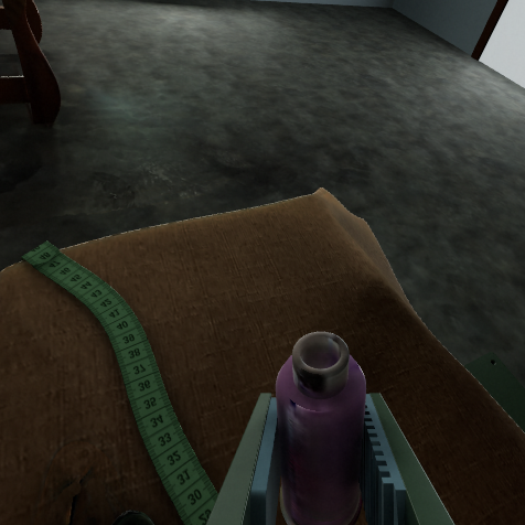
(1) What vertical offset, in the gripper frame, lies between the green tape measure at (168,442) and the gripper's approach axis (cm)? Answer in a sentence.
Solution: It's 4.4 cm down.
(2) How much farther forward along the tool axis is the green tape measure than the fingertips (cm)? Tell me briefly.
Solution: 8.2 cm.
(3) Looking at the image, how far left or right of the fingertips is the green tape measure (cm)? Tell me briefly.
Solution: 7.3 cm to the left or so.
